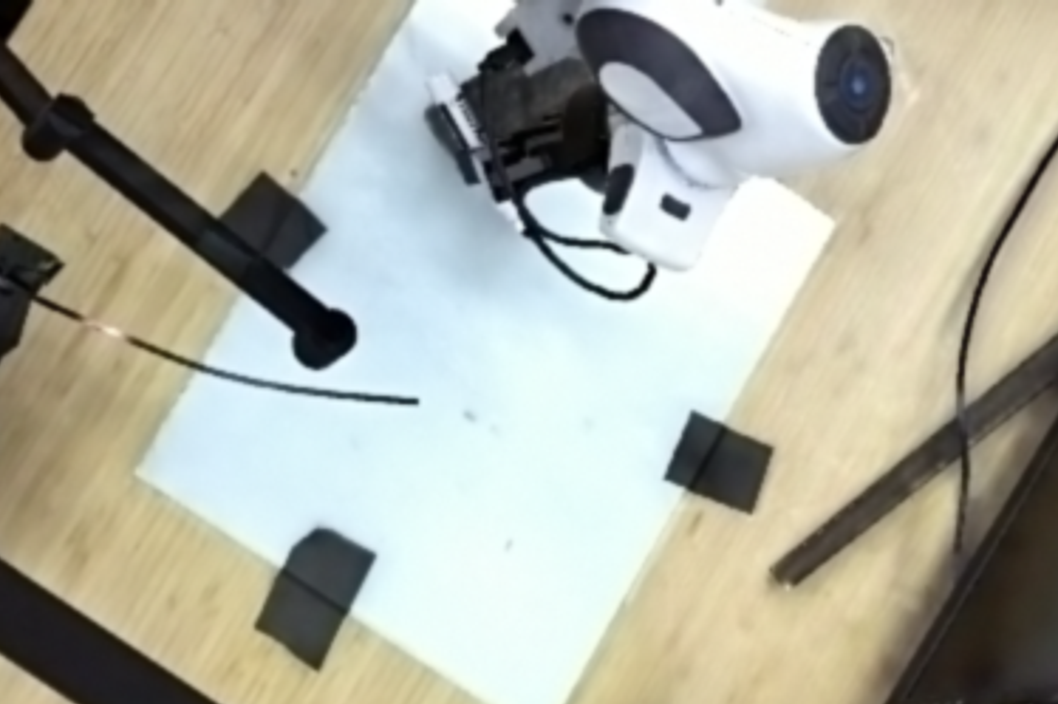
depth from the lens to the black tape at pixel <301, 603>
14.3ft
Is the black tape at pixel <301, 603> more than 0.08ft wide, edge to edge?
yep
